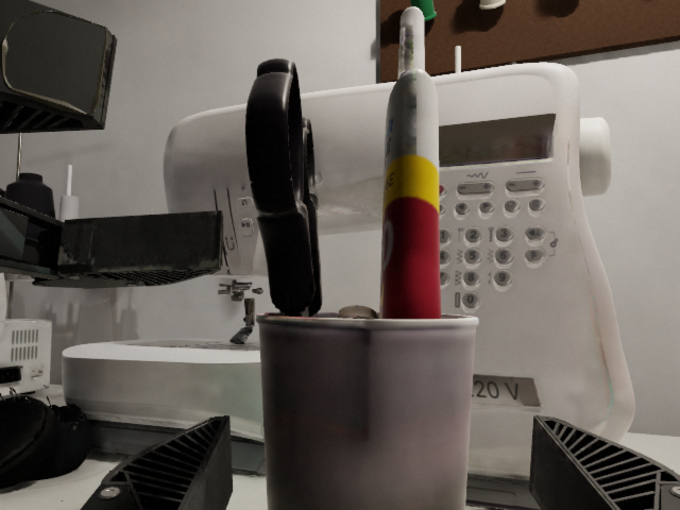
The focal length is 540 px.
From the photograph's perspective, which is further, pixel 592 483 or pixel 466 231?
pixel 466 231

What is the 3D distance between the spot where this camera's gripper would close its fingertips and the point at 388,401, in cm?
6.0

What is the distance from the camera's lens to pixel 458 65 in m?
0.488

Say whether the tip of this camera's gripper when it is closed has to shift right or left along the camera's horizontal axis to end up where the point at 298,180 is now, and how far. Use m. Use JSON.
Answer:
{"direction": "left", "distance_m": 0.021}

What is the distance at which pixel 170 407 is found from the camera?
0.408 meters

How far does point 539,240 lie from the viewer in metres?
0.358

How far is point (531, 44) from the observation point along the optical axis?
61.5 centimetres

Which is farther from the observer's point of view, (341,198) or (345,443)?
(341,198)

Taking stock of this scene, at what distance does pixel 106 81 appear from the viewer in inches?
5.09

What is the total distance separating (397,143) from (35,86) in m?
0.104

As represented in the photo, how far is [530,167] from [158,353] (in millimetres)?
324

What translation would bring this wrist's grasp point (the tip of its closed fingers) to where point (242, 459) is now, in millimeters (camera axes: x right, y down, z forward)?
(-79, 88, 201)

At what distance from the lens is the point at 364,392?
5.67 inches

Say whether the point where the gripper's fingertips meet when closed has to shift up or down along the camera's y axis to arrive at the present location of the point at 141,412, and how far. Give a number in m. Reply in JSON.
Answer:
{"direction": "down", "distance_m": 0.059}

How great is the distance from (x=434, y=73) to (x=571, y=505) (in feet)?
1.925

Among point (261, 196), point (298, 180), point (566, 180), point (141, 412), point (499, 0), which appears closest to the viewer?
point (261, 196)

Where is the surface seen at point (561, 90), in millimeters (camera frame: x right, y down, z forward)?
(156, -115, 382)

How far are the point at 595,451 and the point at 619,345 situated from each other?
216mm

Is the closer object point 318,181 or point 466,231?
point 466,231

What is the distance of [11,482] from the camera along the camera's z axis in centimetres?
35.9

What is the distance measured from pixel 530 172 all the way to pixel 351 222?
0.166 metres

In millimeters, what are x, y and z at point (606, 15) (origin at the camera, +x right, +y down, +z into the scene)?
(288, -259, 588)

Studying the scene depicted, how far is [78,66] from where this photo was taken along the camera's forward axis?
124 mm

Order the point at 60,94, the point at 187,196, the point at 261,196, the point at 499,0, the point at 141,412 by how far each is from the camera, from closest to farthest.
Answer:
1. the point at 60,94
2. the point at 261,196
3. the point at 141,412
4. the point at 187,196
5. the point at 499,0

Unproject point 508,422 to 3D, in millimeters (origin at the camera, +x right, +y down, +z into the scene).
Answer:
(105, 105, 341)

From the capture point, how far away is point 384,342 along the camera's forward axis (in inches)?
5.69

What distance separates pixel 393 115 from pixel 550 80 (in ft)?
0.832
